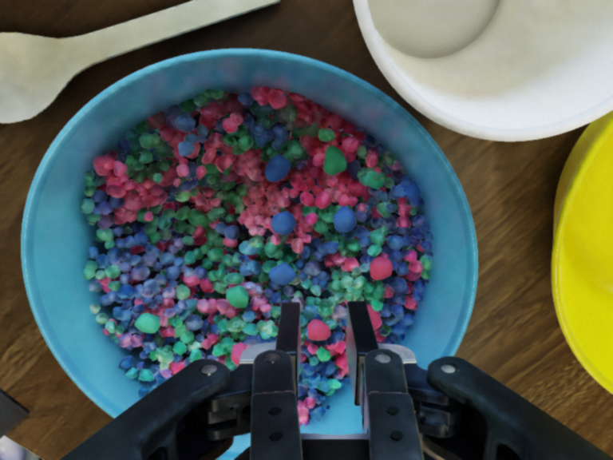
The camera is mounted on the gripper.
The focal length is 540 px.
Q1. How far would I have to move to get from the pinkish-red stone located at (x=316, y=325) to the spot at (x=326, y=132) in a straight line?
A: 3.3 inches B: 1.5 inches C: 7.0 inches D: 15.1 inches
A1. A

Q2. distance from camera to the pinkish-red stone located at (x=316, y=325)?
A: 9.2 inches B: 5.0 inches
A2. A

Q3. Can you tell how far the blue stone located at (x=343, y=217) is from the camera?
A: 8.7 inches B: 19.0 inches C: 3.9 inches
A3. A

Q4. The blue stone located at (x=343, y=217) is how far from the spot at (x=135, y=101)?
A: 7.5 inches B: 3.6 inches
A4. B

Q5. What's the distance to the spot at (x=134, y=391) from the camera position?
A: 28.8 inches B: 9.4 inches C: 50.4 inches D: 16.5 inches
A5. B

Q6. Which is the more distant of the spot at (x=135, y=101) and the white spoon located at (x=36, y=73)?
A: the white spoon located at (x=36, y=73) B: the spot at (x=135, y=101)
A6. A

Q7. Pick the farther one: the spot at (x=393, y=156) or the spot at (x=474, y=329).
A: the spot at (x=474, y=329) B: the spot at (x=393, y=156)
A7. A

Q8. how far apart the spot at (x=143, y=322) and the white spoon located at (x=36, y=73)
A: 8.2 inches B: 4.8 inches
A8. B

